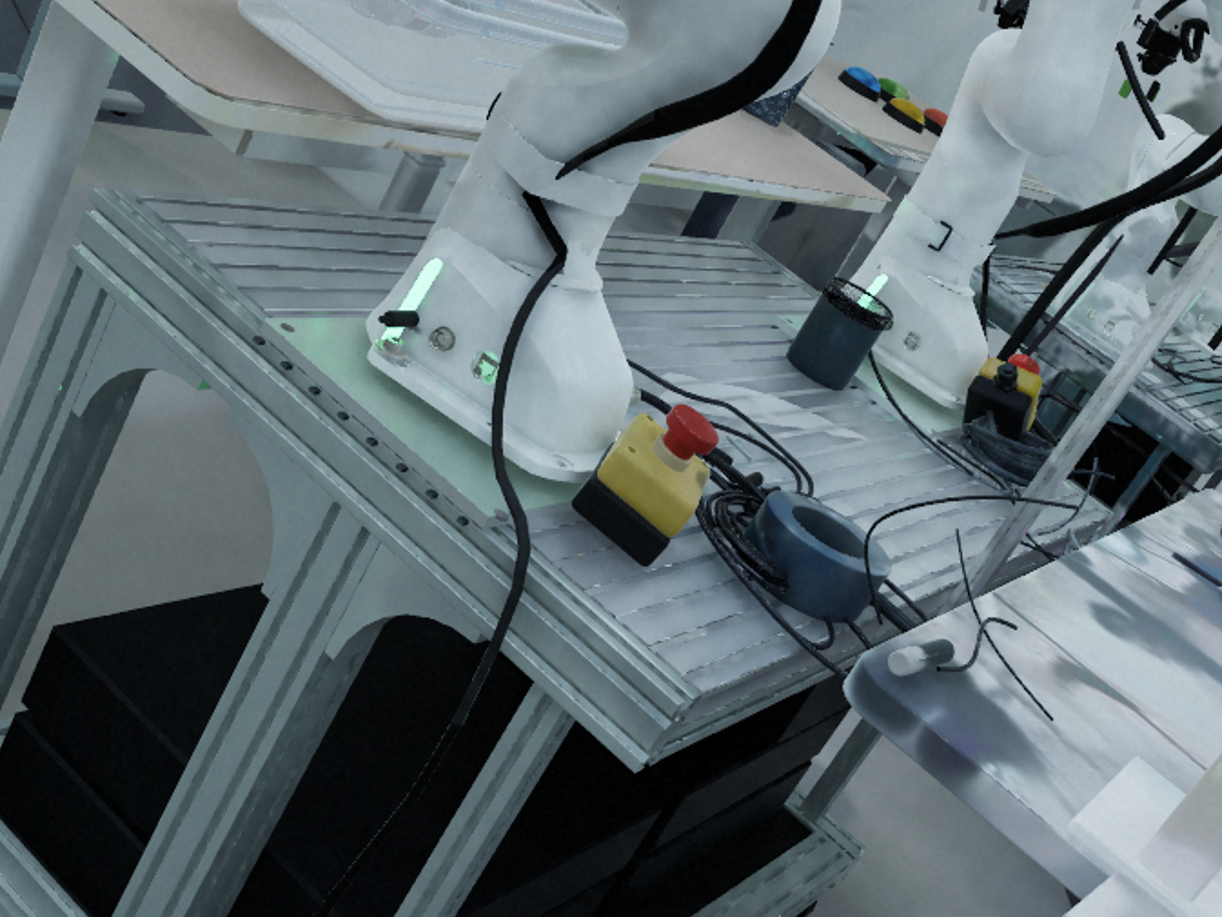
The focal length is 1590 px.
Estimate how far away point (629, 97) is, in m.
1.05
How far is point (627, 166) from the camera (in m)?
1.10
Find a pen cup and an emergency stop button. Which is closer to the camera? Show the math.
Pen cup: at (837, 338), depth ≈ 171.2 cm
Emergency stop button: at (640, 507), depth ≈ 110.1 cm
Depths: 110.1 < 171.2
Closer to the camera: emergency stop button
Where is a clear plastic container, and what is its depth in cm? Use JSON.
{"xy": [409, 71], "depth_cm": 116.5}
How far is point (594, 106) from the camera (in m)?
1.06
